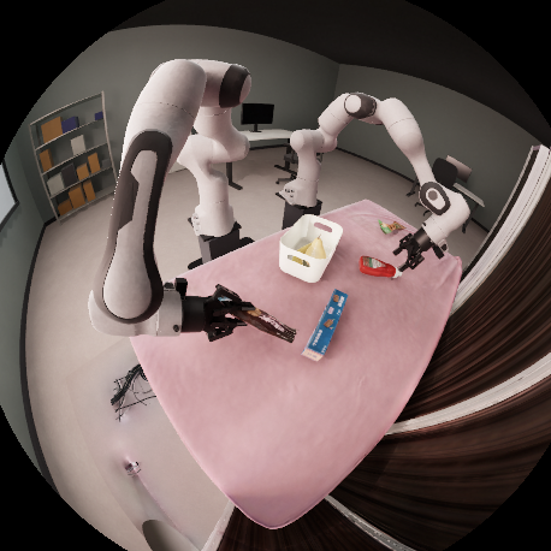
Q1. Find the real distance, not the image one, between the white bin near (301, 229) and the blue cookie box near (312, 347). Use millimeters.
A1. around 473 millimetres

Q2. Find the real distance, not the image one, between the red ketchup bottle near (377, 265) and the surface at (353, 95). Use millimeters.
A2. around 616 millimetres

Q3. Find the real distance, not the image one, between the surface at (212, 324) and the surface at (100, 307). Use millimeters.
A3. around 241 millimetres

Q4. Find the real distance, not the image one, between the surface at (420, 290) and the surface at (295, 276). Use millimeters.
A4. around 507 millimetres

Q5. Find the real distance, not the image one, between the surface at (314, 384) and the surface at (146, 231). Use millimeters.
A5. around 458 millimetres

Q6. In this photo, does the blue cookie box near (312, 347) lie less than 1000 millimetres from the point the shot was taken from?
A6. yes

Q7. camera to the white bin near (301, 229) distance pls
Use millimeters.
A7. around 790 millimetres

